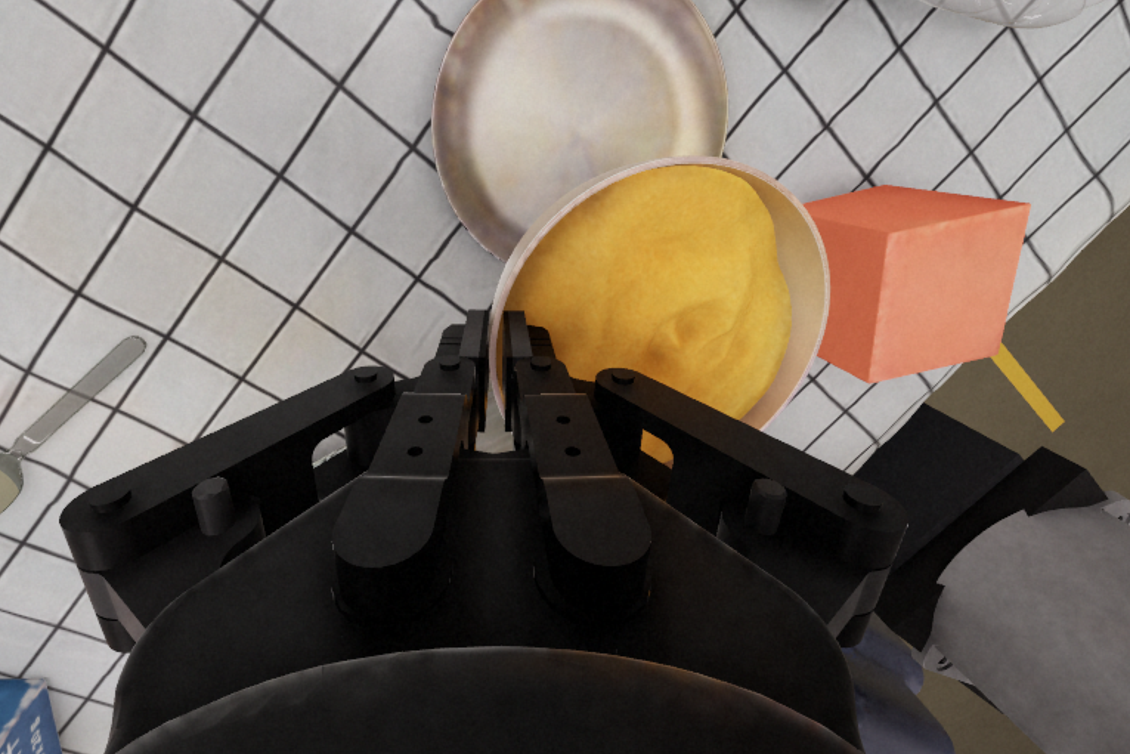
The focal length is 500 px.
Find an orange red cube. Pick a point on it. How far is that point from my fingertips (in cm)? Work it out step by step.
Where the fingertips would meet: pixel (495, 347), depth ≈ 15.5 cm
Orange red cube: pixel (901, 303), depth ≈ 21.1 cm
Forward = object depth − fingertip depth = 21.1 − 15.5 = 5.6 cm
Right of the fingertips ≈ 17.0 cm
Down from the fingertips ≈ -1.5 cm
Total distance = √(forward² + right² + down²) = √(5.6² + 17.0² + (-1.5)²) = 18.0 cm
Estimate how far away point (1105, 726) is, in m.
0.28
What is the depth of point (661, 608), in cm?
6.0
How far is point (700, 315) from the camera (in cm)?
17.2
